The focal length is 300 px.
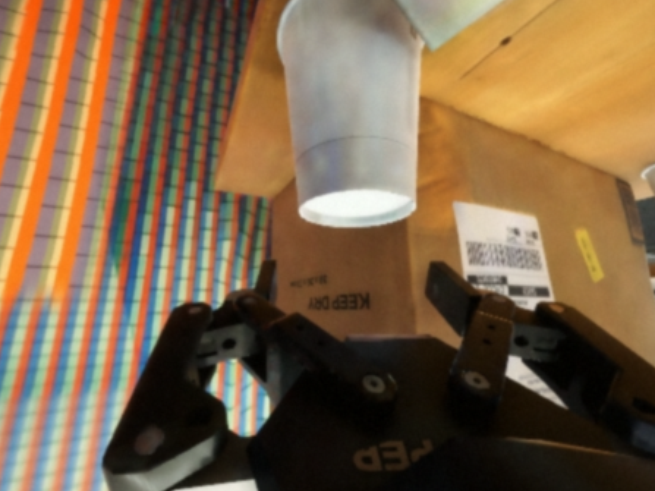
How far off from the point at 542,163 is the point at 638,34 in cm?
11.8

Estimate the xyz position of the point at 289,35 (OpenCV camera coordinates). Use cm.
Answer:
(-2.1, -11.4, 15.4)

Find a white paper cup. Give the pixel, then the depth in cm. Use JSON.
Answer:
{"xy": [374, 159], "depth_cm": 12.9}

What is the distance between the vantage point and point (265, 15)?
0.158m

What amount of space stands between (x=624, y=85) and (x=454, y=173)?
141 mm

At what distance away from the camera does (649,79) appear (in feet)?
0.729

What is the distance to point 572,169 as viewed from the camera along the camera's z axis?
0.320m

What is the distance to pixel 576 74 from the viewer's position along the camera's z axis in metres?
0.213

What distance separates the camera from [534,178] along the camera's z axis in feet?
0.903

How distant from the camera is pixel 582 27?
0.176m

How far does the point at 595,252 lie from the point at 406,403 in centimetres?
33.1

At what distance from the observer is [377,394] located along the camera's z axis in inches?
2.82

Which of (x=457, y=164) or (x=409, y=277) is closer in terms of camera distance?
(x=409, y=277)

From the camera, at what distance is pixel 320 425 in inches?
2.78

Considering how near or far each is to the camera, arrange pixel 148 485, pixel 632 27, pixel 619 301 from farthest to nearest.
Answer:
pixel 619 301, pixel 632 27, pixel 148 485

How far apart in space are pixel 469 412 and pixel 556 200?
286 mm

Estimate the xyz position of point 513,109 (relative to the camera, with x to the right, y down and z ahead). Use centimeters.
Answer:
(15.2, -11.4, 24.9)

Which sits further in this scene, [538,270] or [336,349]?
[538,270]
